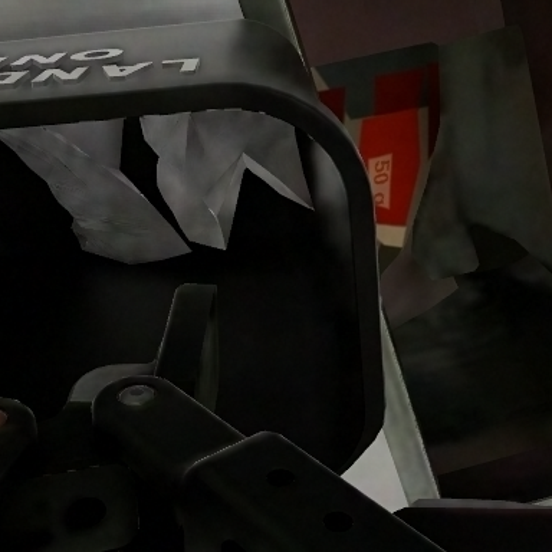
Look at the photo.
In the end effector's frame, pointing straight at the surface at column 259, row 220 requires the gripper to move down.
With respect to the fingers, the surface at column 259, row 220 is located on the left.
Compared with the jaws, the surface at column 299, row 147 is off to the left.
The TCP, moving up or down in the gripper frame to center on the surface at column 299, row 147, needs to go 2.3 cm down.
